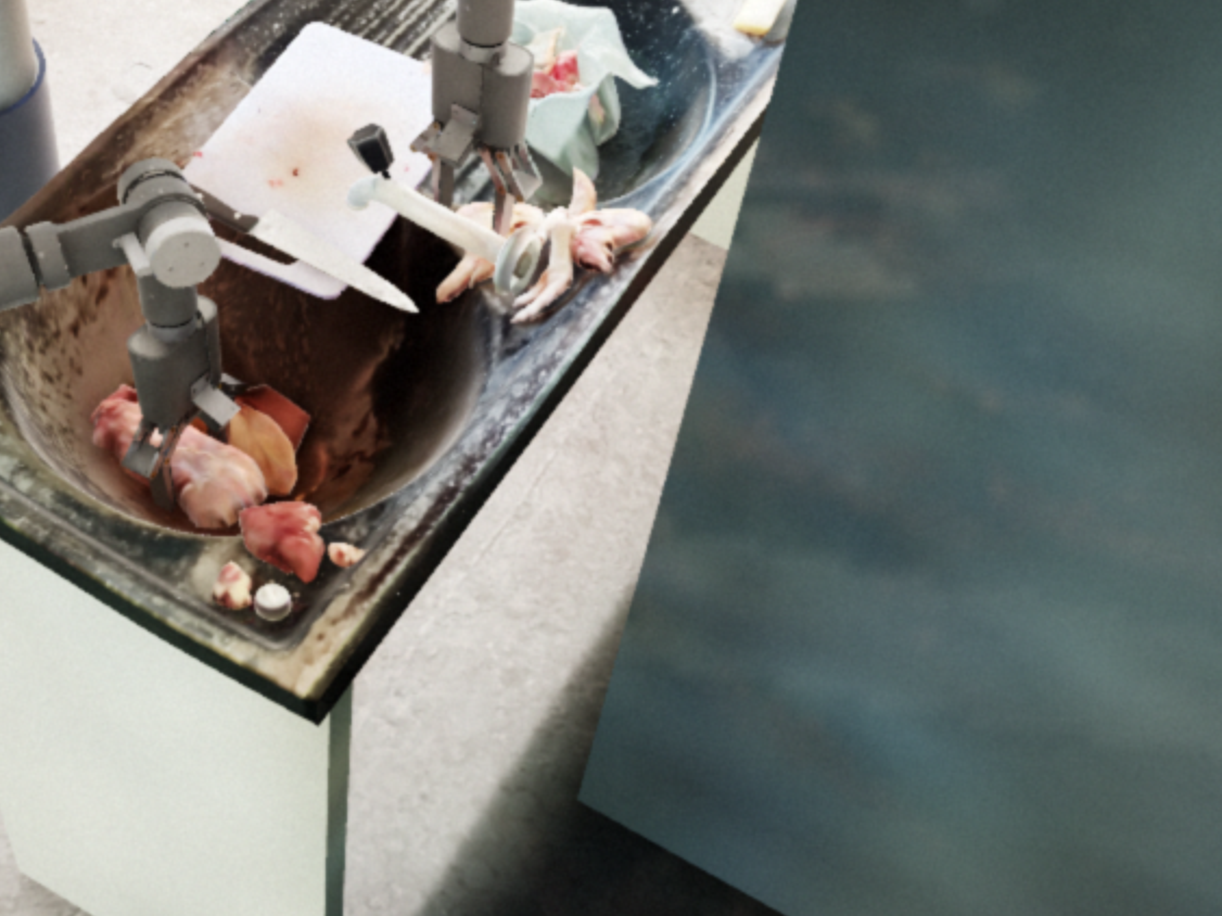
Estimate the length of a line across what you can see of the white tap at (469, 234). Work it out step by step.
Actual size ≈ 15.4 cm
Opposite edges: (367, 176), (533, 271)
Size in pixels = √((533 - 367)² + (271 - 176)²) = 191 px
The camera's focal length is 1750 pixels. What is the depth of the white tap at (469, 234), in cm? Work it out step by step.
Depth = focal length · actual size / size in pixels = 1750 · 15.4 / 191 = 141.1 cm
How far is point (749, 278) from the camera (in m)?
1.482
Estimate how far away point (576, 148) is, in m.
1.873
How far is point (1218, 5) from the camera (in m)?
1.114
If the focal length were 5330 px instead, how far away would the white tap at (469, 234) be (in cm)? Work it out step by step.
Depth = focal length · actual size / size in pixels = 5330 · 15.4 / 191 = 429.7 cm
